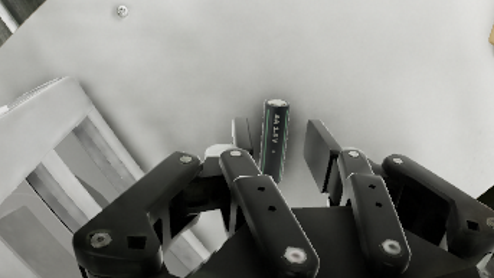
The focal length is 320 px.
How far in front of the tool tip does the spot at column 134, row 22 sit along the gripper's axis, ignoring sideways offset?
Around 19 millimeters.
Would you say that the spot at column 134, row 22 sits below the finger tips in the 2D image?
No.
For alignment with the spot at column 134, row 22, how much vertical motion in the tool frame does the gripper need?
Up 56 millimeters.
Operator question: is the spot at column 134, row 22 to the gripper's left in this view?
Yes.
